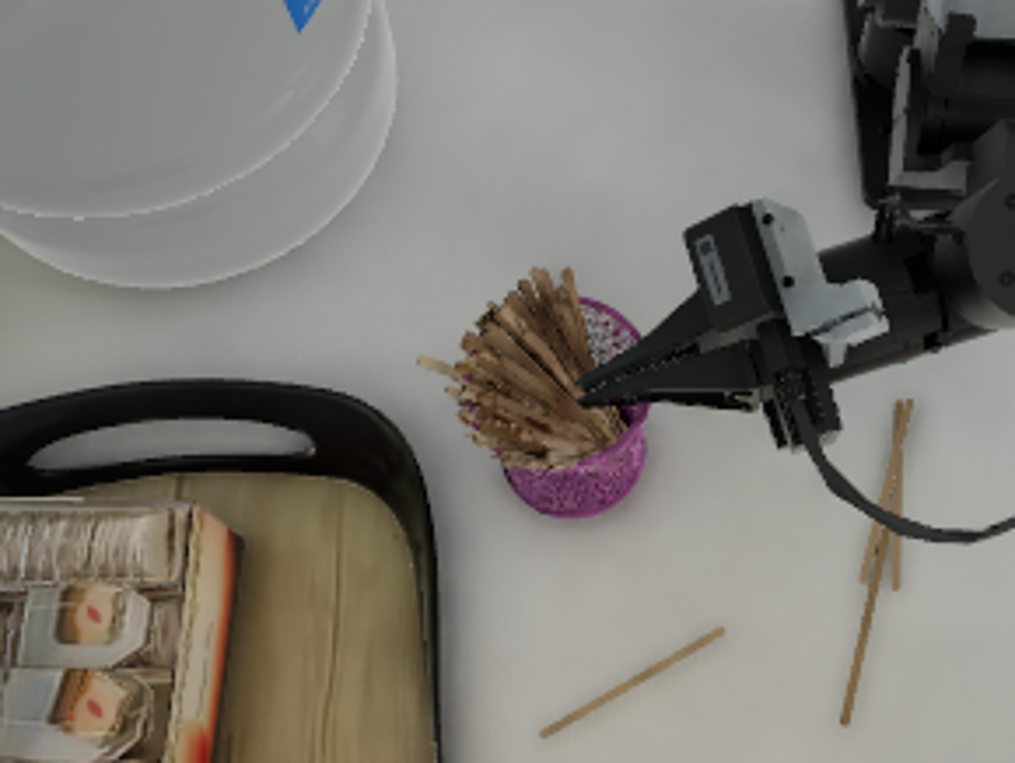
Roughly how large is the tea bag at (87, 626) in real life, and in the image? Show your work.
Actual span ≈ 6.0 cm
Edge pixels: (21, 626), (154, 626)
Apparent span = 154 - 21 = 133 px
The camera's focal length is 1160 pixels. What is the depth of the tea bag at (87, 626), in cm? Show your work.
Distance = focal length * actual span / apparent span = 1160 * 6.0 / 133 = 52.3 cm
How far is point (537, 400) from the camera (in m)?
0.576
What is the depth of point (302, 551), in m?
0.616
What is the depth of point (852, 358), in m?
0.482
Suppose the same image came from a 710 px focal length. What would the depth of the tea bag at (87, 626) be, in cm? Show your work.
Distance = focal length * actual span / apparent span = 710 * 6.0 / 133 = 32.0 cm
